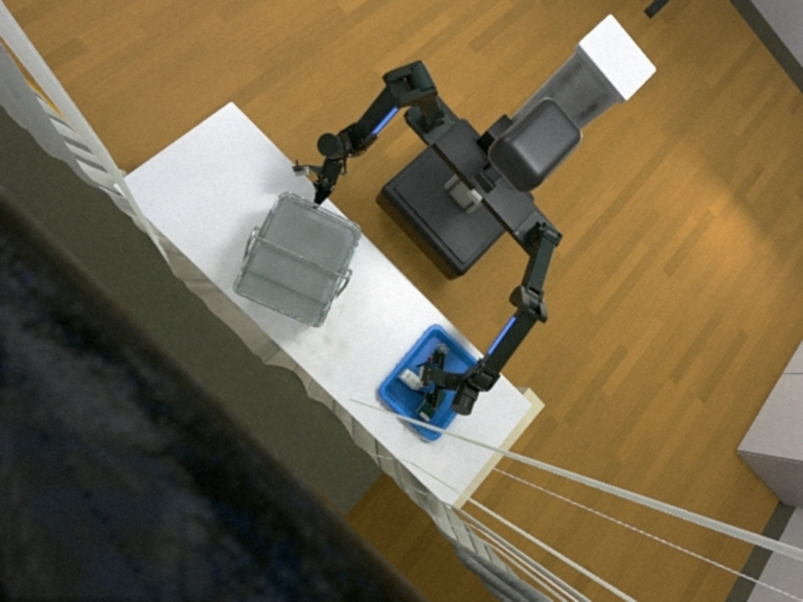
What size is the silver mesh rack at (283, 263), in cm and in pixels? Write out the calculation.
Physical size ≈ 32.9 cm
Opposite edges: (276, 311), (322, 207)
Size in the image = √((322 − 276)² + (311 − 207)²) = 114 px
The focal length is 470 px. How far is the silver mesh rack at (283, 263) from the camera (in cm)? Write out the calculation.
Depth = focal length × physical size ÷ size in the image = 470 × 32.9 ÷ 114 = 135.6 cm
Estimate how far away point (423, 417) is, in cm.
146.9
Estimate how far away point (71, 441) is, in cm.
53.5
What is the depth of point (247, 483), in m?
1.084
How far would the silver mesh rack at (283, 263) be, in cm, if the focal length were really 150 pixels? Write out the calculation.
Depth = focal length × physical size ÷ size in the image = 150 × 32.9 ÷ 114 = 43.3 cm
